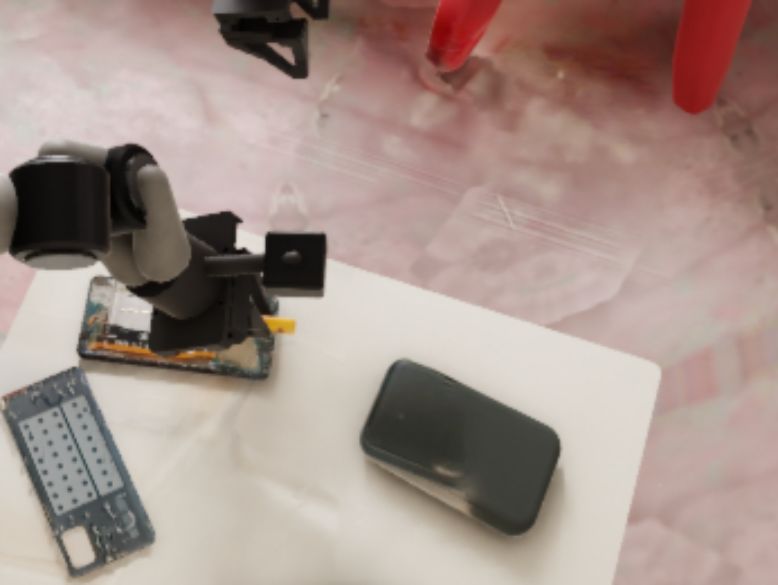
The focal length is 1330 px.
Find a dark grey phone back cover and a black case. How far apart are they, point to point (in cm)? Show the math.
Dark grey phone back cover: at (88, 498), depth ≈ 101.6 cm
Black case: at (421, 417), depth ≈ 102.1 cm
Offset across the image ≈ 26.2 cm
Depth offset = 102.1 − 101.6 = 0.5 cm
Total distance = √(offset across the image² + depth offset²) = √(26.2² + 0.5²) = 26.2 cm
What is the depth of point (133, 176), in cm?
86.5
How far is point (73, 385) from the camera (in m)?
1.06
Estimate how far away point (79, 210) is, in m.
0.81
